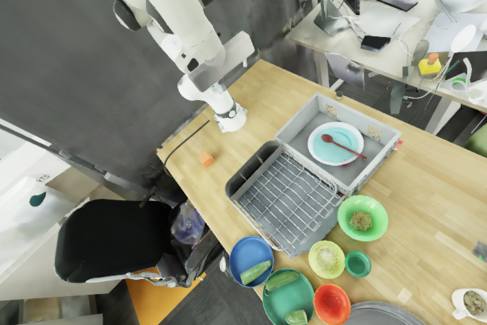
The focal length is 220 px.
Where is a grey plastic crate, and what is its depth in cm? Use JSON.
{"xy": [307, 118], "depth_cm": 104.9}
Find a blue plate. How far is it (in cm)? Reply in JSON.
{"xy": [257, 251], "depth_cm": 87.8}
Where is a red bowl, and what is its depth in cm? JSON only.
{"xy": [333, 302], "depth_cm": 72.3}
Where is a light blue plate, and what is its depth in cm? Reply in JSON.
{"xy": [327, 153], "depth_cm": 94.9}
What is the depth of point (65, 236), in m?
1.00
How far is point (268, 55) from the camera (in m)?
1.55
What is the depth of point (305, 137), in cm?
103.8
